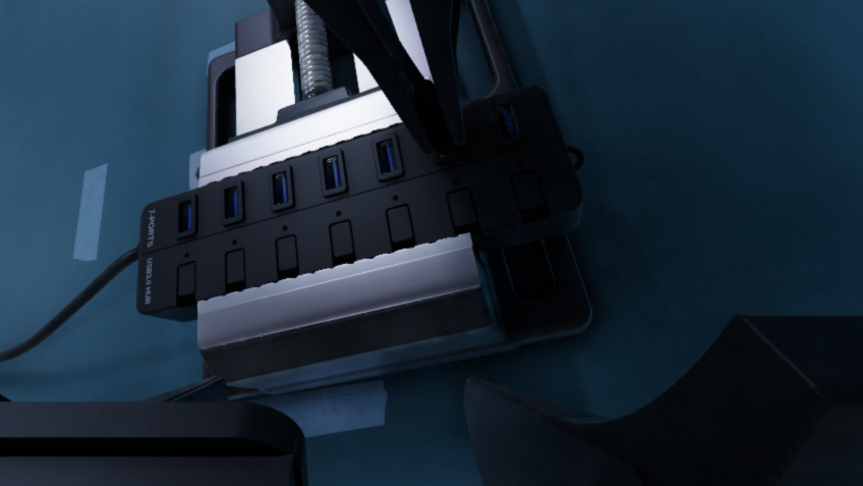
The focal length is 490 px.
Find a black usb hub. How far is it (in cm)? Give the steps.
Position in the image: (353, 195)
Edges: (138, 256), (580, 150)
Apparent size = sqrt((580 - 138)**2 + (256 - 150)**2) = 455 px
True size ~ 16.5 cm
Distance from the camera = focal length * true size / apparent size = 490 * 16.5 / 455 = 17.8 cm
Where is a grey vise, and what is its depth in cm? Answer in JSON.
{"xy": [381, 330], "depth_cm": 15.7}
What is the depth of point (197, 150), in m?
0.287
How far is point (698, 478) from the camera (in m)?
0.056
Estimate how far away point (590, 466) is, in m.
0.078
